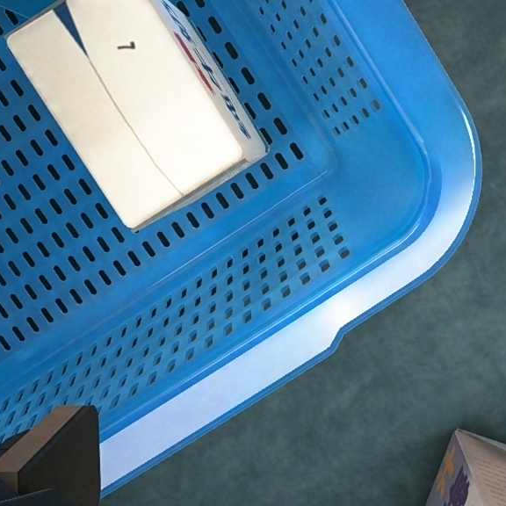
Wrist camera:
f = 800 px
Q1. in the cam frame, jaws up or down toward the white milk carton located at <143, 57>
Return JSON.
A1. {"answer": "up"}

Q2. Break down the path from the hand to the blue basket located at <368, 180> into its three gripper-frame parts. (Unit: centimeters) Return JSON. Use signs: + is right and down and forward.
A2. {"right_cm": 1.8, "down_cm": -5.0, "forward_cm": 13.3}

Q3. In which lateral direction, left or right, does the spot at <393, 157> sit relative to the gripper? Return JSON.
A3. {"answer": "right"}

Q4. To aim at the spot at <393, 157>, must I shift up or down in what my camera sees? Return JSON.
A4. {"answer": "up"}

